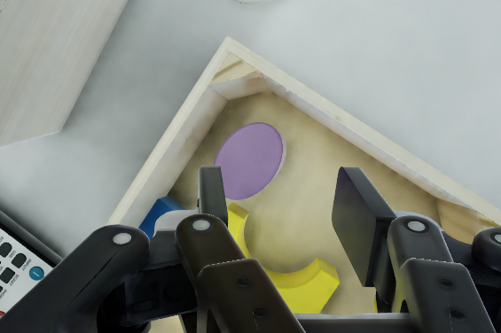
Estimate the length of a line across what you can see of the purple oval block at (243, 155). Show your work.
Actual span ≈ 2.4 cm
Edges: (227, 139), (270, 182)
Span in pixels = √((270 - 227)² + (182 - 139)²) = 61 px
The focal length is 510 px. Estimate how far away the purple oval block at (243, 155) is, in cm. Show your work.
Distance = focal length · actual span / span in pixels = 510 · 2.4 / 61 = 20.1 cm
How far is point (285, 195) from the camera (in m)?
0.254
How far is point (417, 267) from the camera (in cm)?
10.1
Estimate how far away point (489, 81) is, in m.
0.257
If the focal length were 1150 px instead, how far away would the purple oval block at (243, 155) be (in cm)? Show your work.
Distance = focal length · actual span / span in pixels = 1150 · 2.4 / 61 = 45.2 cm
